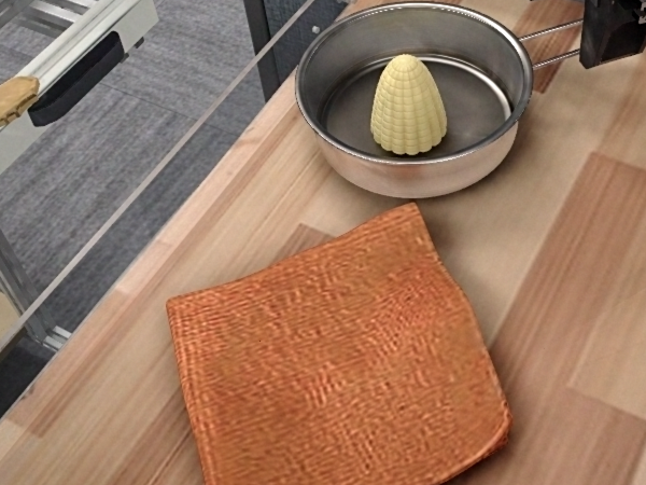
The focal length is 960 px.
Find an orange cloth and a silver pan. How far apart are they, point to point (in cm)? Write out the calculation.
Orange cloth: at (304, 387), depth ≈ 31.5 cm
Silver pan: at (493, 86), depth ≈ 41.8 cm
Difference across the image ≈ 12.5 cm
Depth difference = 41.8 - 31.5 = 10.3 cm
Straight-line distance = √(difference across the image² + depth difference²) = √(12.5² + 10.3²) = 16.2 cm
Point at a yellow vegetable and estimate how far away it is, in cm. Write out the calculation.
Position in the image: (406, 110)
Opposite edges: (373, 101), (443, 107)
Span in pixels = √((443 - 373)² + (107 - 101)²) = 70 px
Real span ≈ 2.9 cm
Depth = focal length × real span / span in pixels = 960 × 2.9 / 70 = 39.8 cm
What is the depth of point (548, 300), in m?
0.34
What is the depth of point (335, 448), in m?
0.30
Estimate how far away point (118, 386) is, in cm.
33.1
